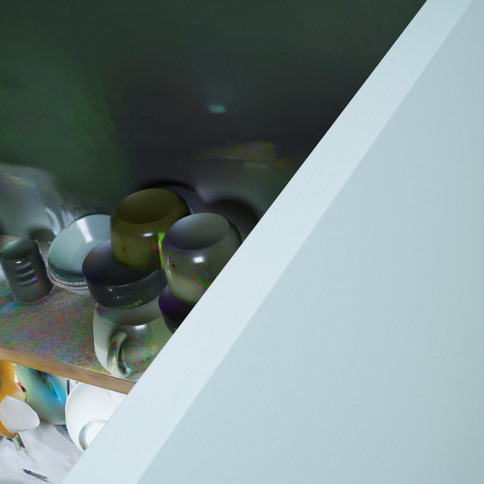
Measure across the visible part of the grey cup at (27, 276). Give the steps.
Real span ≈ 5.9 cm
Edges: (14, 240), (36, 301)
Apparent span = √((36 - 14)² + (301 - 240)²) = 65 px
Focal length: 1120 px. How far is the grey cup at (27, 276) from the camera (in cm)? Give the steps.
Depth = focal length × real span / apparent span = 1120 × 5.9 / 65 = 101.7 cm
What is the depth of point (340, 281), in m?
0.396
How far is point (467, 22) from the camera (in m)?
0.484
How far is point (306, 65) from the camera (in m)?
0.834
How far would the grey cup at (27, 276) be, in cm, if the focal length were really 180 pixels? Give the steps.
Depth = focal length × real span / apparent span = 180 × 5.9 / 65 = 16.3 cm
